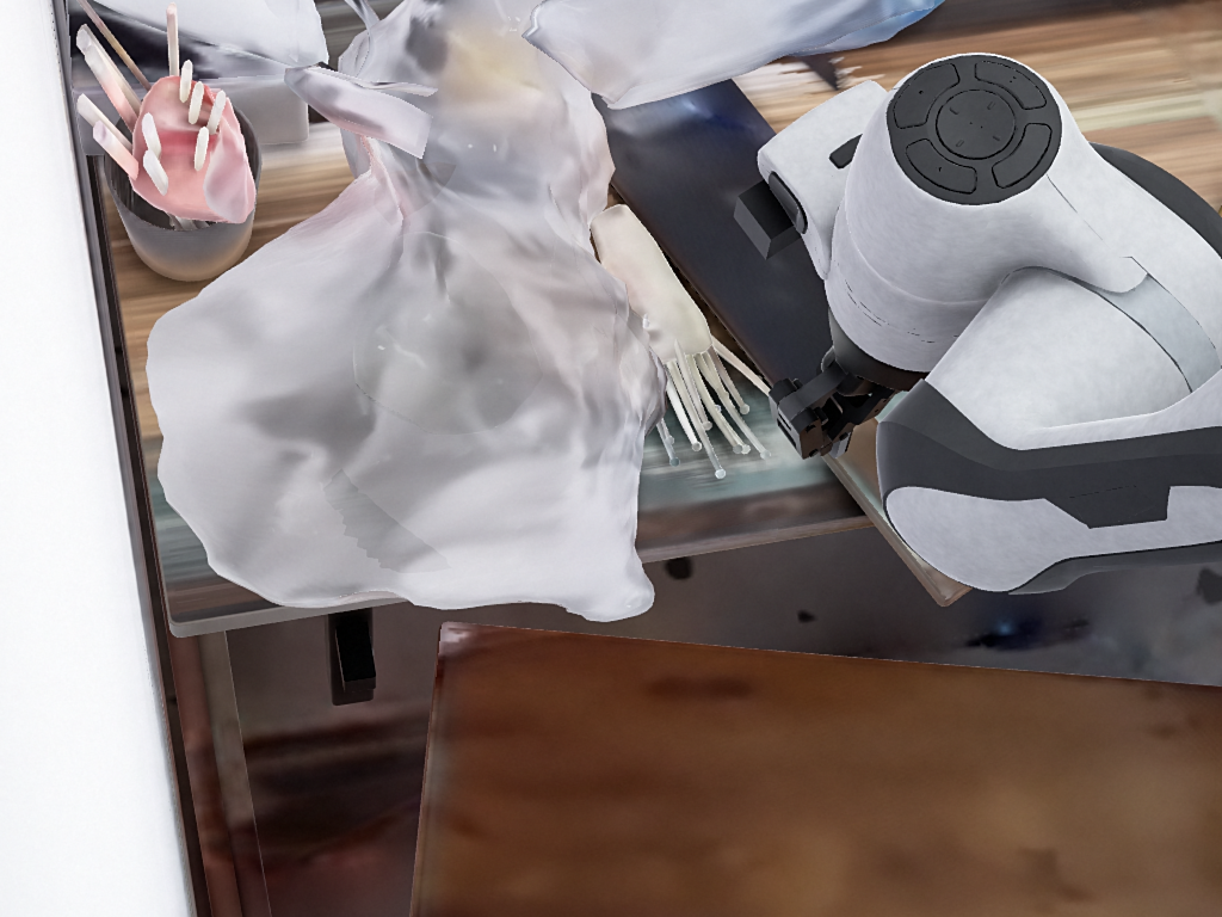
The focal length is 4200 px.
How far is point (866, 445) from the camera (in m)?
2.063
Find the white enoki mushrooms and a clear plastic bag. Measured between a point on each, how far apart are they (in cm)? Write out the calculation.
White enoki mushrooms: at (636, 253), depth ~ 209.4 cm
Clear plastic bag: at (356, 417), depth ~ 195.2 cm
Offset in the image plane ~ 15.5 cm
Depth offset = 209.4 - 195.2 = 14.2 cm
Straight-line distance = sqrt(offset in the image plane**2 + depth offset**2) = sqrt(15.5**2 + 14.2**2) = 21.0 cm
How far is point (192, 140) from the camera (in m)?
1.950
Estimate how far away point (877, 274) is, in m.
1.757
